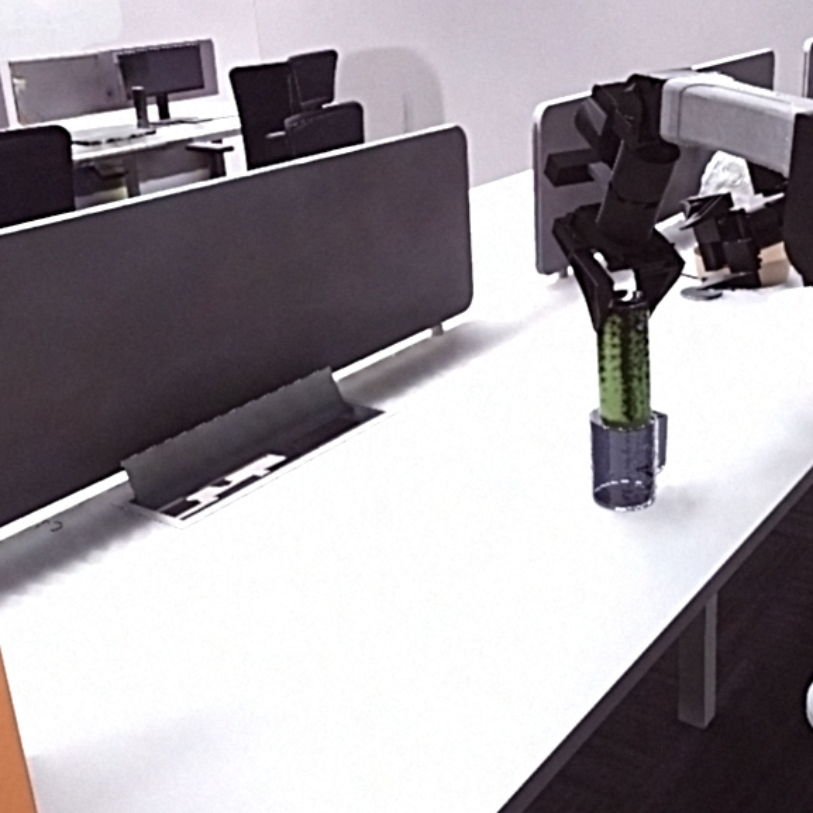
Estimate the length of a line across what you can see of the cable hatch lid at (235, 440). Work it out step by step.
Physical size ~ 7.0 cm
Endpoints: (224, 414), (246, 463)
Size in the image = sqrt((246 - 224)**2 + (463 - 414)**2) = 54 px
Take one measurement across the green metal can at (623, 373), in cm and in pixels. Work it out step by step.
Physical size ~ 14.9 cm
Endpoints: (621, 289), (625, 428)
Size in the image = sqrt((625 - 621)**2 + (428 - 289)**2) = 139 px
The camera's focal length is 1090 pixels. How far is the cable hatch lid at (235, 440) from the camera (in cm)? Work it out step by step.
Depth = focal length * physical size / size in the image = 1090 * 7.0 / 54 = 141.3 cm
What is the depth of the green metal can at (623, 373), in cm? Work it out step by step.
Depth = focal length * physical size / size in the image = 1090 * 14.9 / 139 = 116.8 cm
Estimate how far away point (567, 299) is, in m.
1.99
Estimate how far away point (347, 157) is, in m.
1.59
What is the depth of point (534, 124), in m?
1.97
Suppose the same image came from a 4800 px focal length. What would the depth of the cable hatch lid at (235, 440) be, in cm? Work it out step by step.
Depth = focal length * physical size / size in the image = 4800 * 7.0 / 54 = 622.2 cm
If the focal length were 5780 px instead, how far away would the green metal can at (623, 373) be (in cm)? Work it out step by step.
Depth = focal length * physical size / size in the image = 5780 * 14.9 / 139 = 619.6 cm
